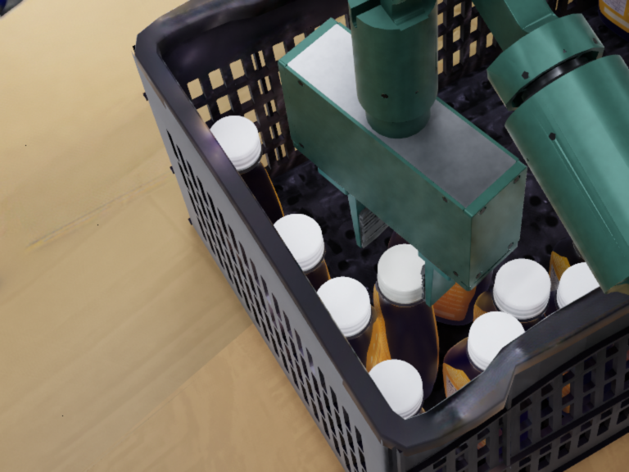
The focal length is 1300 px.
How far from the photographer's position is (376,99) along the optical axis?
675 millimetres

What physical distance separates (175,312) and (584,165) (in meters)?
0.571

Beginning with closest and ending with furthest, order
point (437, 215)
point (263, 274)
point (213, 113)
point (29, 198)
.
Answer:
point (437, 215), point (263, 274), point (213, 113), point (29, 198)

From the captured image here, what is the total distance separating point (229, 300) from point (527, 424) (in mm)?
299

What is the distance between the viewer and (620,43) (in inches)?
45.37

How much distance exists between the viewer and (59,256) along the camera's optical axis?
111.3 cm

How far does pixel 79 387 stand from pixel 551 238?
39.9 centimetres

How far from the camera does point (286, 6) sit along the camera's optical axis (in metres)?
0.934

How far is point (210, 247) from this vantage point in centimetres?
106.1

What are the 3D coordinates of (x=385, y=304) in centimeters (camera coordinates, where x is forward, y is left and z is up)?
(90.5, -4.9, -4.7)

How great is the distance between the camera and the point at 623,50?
114.9 centimetres

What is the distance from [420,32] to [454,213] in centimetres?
11.0

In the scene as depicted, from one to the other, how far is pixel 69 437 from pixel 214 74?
0.369m

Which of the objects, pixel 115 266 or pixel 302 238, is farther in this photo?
pixel 115 266

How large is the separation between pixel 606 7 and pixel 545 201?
0.626ft

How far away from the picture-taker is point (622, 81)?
0.562 m

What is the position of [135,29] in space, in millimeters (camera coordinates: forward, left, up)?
(1233, 169, 195)

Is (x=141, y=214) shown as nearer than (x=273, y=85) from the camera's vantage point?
No

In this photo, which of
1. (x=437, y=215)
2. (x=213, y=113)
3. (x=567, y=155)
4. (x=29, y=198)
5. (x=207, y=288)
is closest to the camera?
(x=567, y=155)

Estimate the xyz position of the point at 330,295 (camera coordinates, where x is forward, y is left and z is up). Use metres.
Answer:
(0.864, -0.011, -0.039)

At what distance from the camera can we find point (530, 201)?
1.079 m

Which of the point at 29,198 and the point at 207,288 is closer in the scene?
the point at 207,288

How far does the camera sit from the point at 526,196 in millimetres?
1082
